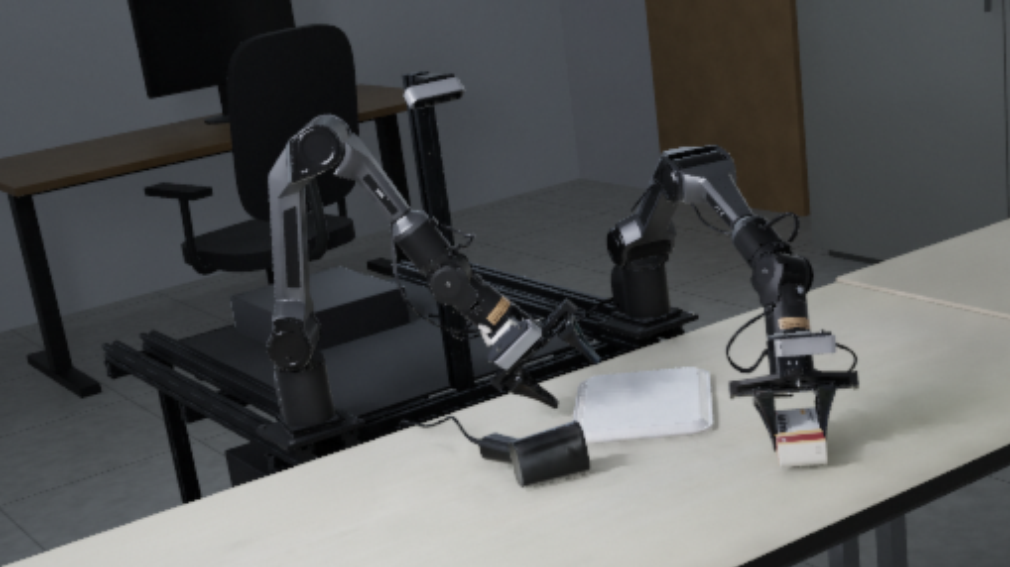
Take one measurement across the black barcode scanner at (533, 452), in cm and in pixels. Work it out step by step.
Real span ≈ 6.4 cm
Opposite edges: (531, 434), (538, 483)
Apparent span = √((538 - 531)² + (483 - 434)²) = 49 px
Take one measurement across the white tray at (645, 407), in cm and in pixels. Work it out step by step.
Real span ≈ 19.8 cm
Opposite edges: (573, 411), (712, 399)
Apparent span = √((712 - 573)² + (411 - 399)²) = 140 px
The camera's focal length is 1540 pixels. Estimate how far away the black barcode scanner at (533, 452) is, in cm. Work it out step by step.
Distance = focal length × real span / apparent span = 1540 × 6.4 / 49 = 201.1 cm
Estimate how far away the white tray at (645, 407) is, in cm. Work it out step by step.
Distance = focal length × real span / apparent span = 1540 × 19.8 / 140 = 217.8 cm
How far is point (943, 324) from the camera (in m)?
2.393
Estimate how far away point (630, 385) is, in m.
2.254
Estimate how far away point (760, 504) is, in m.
1.840
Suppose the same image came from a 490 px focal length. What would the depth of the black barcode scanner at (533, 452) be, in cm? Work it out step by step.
Distance = focal length × real span / apparent span = 490 × 6.4 / 49 = 64.0 cm
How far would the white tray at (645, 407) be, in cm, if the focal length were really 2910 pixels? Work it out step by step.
Distance = focal length × real span / apparent span = 2910 × 19.8 / 140 = 411.6 cm
